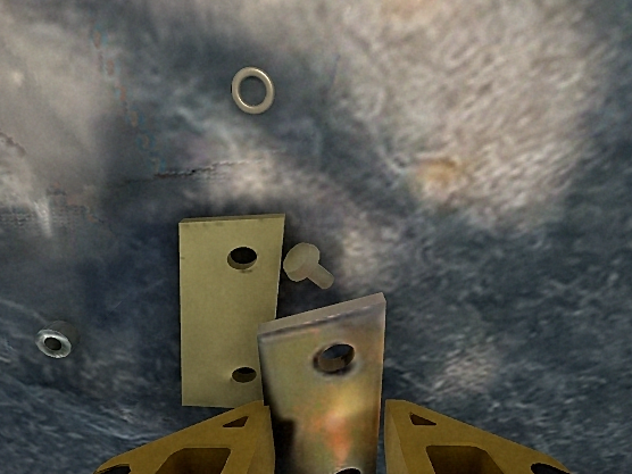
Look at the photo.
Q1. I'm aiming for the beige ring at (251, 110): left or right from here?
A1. Left.

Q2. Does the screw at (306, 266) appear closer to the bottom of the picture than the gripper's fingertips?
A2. No.

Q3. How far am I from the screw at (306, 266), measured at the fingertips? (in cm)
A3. 3.6 centimeters.

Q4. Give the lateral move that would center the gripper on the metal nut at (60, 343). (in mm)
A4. 84 millimeters left.

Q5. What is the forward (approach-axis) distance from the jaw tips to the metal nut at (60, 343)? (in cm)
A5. 2.5 centimeters.

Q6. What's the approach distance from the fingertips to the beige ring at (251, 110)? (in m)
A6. 0.025 meters.

